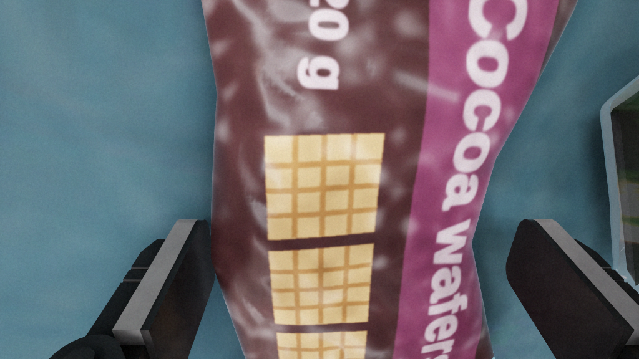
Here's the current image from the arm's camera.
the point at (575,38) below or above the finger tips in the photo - above
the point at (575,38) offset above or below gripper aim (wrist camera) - up 2.0 inches
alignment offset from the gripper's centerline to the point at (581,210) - right 3.6 inches; down 0.6 inches
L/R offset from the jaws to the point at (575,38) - right 2.5 inches
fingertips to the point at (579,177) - 3.6 inches
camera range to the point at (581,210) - 5.7 inches
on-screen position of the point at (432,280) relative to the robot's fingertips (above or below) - below
